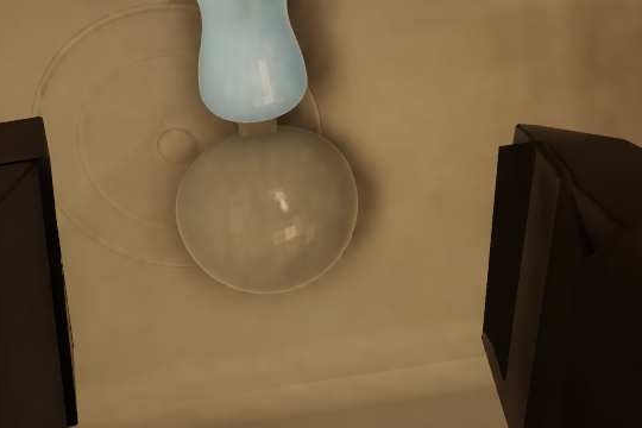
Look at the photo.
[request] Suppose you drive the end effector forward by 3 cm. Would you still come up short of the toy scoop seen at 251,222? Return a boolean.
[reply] True
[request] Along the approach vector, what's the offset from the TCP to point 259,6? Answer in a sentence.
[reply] Looking down the gripper's axis, the fingertips are behind point 259,6 by 6.0 cm.
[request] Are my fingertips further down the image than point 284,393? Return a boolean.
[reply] False.
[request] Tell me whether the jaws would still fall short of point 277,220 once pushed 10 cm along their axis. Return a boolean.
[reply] False
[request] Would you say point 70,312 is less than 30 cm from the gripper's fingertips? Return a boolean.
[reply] True
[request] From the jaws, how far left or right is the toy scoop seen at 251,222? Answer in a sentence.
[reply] Lining my fingers up with the toy scoop seen at 251,222 takes a sideways move of 0.3 cm left.
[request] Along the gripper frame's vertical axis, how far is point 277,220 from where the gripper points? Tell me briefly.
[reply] The gripper should go 2.6 cm down.
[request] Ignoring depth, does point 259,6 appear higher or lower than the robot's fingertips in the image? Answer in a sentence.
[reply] Point 259,6 is higher in the image.
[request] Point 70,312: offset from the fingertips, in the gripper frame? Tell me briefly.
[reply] You'd move 4.3 cm left, 5.9 cm down and 8.6 cm forward.
